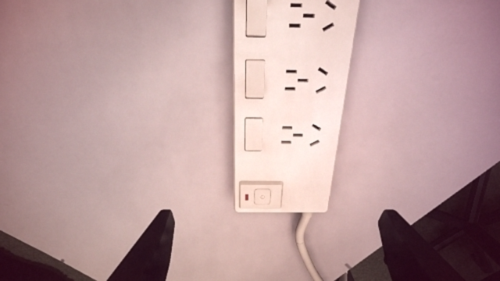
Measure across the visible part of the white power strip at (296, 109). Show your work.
Real size ≈ 8.7 cm
Edges: (232, 109), (343, 109)
Size in the image = 343 − 232 = 111 px
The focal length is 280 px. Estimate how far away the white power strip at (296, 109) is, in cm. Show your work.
Depth = focal length × real size ÷ size in the image = 280 × 8.7 ÷ 111 = 21.9 cm
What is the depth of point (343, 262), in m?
0.32
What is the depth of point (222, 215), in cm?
29.2
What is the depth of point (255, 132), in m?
0.23
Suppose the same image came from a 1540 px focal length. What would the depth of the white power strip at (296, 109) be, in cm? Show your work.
Depth = focal length × real size ÷ size in the image = 1540 × 8.7 ÷ 111 = 120.7 cm
